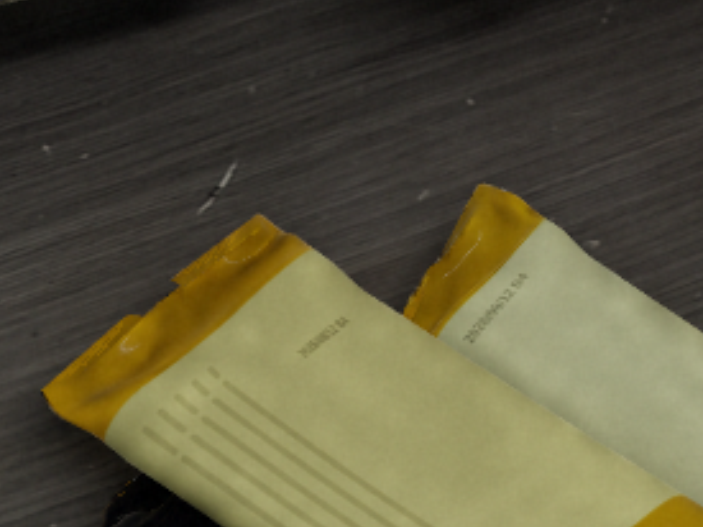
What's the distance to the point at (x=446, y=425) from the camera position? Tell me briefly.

73.5 centimeters.

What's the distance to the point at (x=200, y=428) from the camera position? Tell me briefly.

73.9 centimeters.

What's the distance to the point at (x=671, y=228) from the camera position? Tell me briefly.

84.3 centimeters.

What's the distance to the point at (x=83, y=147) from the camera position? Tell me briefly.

87.8 centimeters.

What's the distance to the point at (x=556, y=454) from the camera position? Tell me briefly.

72.7 centimeters.

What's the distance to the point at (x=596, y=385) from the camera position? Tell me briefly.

75.5 centimeters.

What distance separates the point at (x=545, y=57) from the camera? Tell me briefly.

89.7 centimeters from the camera.

